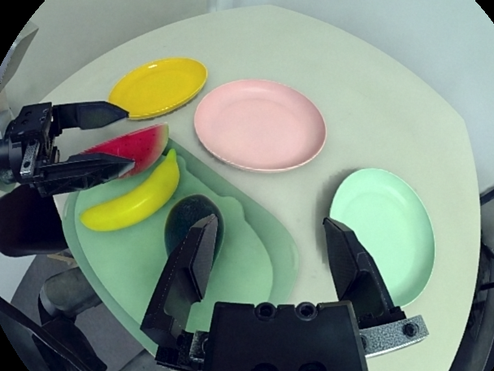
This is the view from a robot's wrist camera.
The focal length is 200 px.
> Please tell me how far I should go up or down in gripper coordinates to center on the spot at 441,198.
0.073 meters down
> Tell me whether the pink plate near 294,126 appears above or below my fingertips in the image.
above
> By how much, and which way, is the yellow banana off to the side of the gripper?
0.135 meters to the left
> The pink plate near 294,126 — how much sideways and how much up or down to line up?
0.042 meters to the right, 0.021 meters up
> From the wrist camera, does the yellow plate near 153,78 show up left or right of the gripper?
left
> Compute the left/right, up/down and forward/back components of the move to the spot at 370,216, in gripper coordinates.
0.144 meters to the right, 0.070 meters down, 0.103 meters forward
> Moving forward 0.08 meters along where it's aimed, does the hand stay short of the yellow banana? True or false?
false
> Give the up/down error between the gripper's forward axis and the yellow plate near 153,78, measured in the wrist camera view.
0.123 meters up
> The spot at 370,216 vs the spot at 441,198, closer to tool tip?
the spot at 370,216
